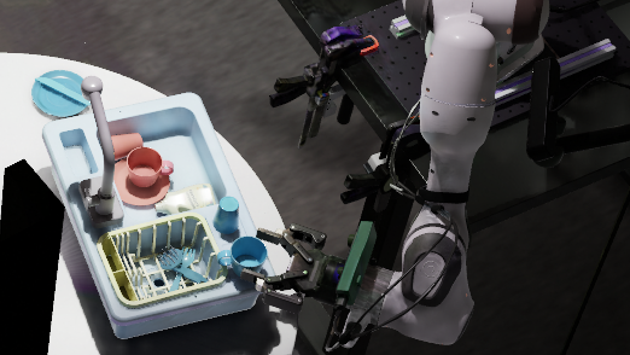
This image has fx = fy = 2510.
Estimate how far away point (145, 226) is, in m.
3.886
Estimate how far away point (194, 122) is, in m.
4.044
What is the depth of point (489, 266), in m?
5.353
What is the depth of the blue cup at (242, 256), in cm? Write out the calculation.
Real size ≈ 6.1 cm
Edge pixels: (234, 270), (255, 236)
Size in pixels = √((255 - 234)² + (270 - 236)²) = 40 px
Distance = focal length × real size / size in pixels = 2510 × 6.1 / 40 = 382.8 cm
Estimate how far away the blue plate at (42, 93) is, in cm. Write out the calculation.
Real size ≈ 8.4 cm
Edge pixels: (31, 92), (75, 114)
Size in pixels = √((75 - 31)² + (114 - 92)²) = 49 px
Distance = focal length × real size / size in pixels = 2510 × 8.4 / 49 = 430.3 cm
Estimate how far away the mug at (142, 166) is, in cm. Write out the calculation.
Real size ≈ 6.2 cm
Edge pixels: (129, 174), (161, 156)
Size in pixels = √((161 - 129)² + (174 - 156)²) = 37 px
Distance = focal length × real size / size in pixels = 2510 × 6.2 / 37 = 420.6 cm
